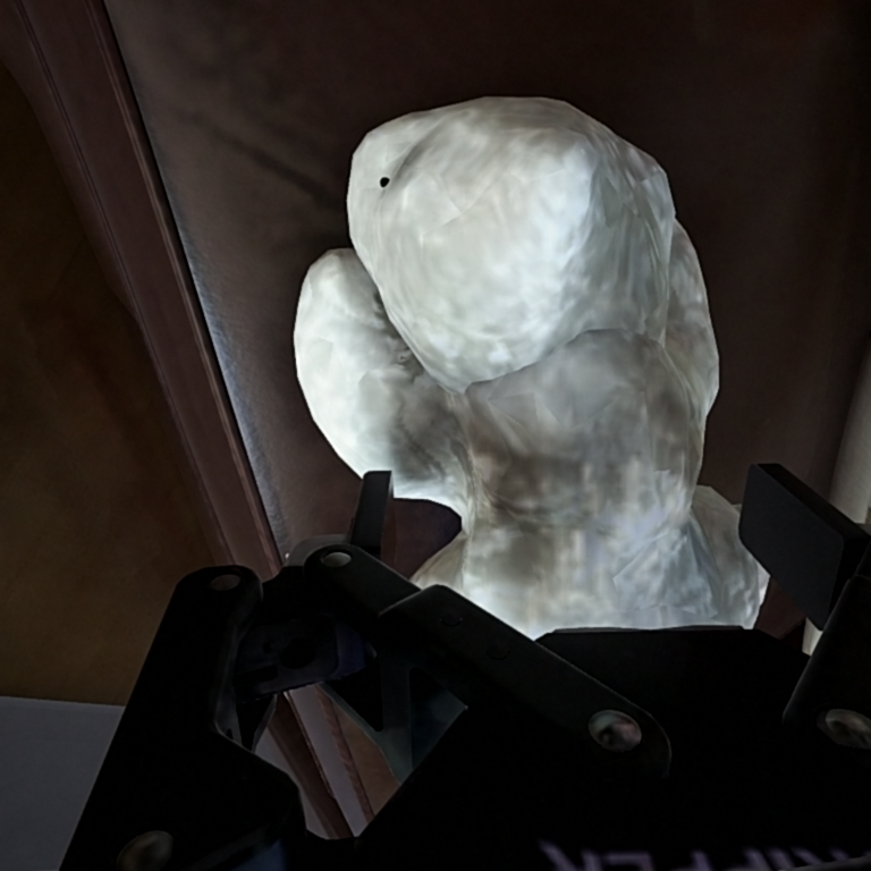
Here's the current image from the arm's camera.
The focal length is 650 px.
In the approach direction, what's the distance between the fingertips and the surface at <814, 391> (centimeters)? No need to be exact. About 14cm.
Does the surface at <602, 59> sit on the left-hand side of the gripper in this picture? no
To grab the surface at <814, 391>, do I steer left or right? I'd say right.
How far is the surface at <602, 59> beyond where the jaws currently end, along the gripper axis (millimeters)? About 72mm along the axis.
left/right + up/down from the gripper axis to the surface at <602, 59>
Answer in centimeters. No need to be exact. You'd move 2cm right and 11cm up.
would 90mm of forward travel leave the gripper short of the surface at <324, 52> no
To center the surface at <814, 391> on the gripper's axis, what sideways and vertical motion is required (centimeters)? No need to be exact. It's 15cm right and 2cm down.
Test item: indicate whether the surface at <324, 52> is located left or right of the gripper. Going by the photo, left.
